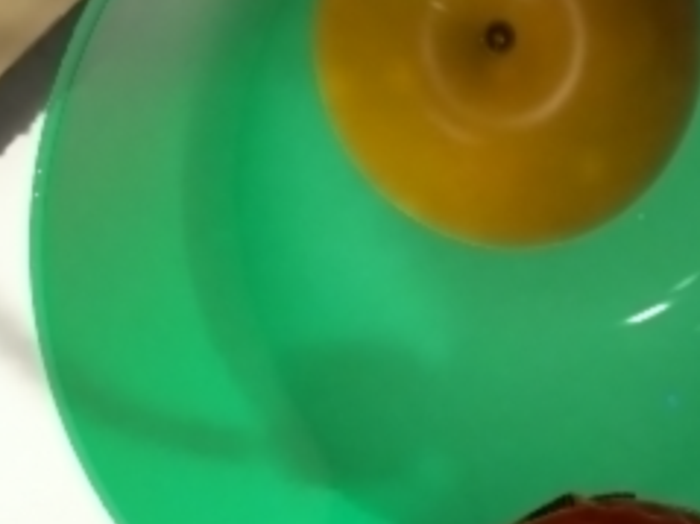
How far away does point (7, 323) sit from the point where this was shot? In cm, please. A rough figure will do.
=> About 28 cm.
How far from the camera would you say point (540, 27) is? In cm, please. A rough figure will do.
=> That's 20 cm.
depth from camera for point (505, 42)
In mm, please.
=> Its depth is about 200 mm.
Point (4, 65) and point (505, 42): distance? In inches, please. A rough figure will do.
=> Somewhere around 3 in.
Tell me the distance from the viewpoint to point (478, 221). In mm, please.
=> Its depth is about 211 mm.
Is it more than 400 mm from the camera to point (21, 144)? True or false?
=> False.
